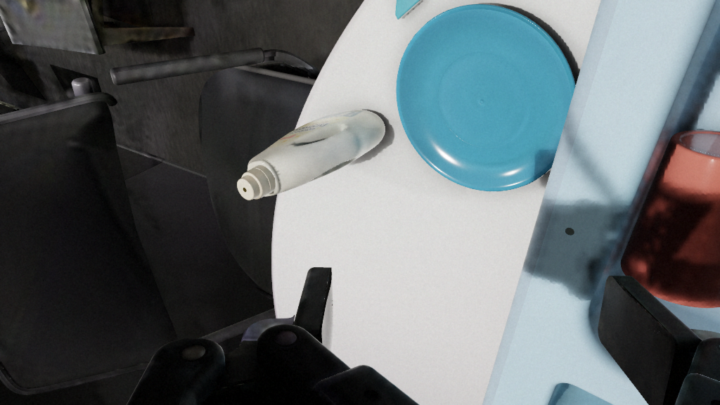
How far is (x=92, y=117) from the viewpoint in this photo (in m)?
0.687

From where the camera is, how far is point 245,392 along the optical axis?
10.7cm

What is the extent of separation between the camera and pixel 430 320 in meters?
0.382

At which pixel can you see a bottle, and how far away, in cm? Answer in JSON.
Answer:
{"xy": [356, 138], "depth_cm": 29.5}

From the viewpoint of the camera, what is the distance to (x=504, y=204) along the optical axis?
0.302 m

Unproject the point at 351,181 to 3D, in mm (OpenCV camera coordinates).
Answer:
(-6, -14, 364)

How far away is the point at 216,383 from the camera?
10.4cm

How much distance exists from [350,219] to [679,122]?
233mm

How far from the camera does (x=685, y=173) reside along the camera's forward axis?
17.3 centimetres

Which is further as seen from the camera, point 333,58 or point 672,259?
point 333,58

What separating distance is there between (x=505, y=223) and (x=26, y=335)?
31.51 inches

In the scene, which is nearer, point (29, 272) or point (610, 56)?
point (610, 56)

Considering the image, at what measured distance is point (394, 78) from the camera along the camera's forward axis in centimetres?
30.6

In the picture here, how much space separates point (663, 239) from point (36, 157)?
0.736m

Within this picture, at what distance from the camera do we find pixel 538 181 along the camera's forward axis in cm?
28.3

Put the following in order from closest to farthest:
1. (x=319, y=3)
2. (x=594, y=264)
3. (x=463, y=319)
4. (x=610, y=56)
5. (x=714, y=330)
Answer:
(x=610, y=56) < (x=594, y=264) < (x=714, y=330) < (x=463, y=319) < (x=319, y=3)

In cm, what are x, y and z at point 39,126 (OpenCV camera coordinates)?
(-40.6, -9.6, 66.1)

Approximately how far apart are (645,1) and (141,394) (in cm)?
14.6

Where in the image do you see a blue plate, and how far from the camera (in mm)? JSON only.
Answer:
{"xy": [450, 84], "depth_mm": 283}
